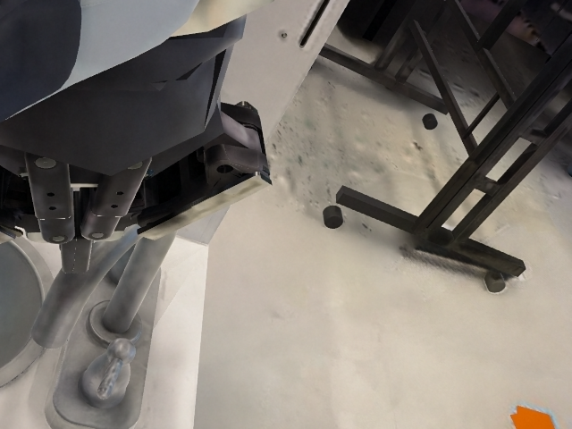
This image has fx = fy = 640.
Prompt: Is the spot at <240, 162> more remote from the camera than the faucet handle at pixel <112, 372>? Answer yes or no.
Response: no

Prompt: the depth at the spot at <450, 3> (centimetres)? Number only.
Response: 166.0

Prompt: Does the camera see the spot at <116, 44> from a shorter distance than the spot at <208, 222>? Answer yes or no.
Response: yes

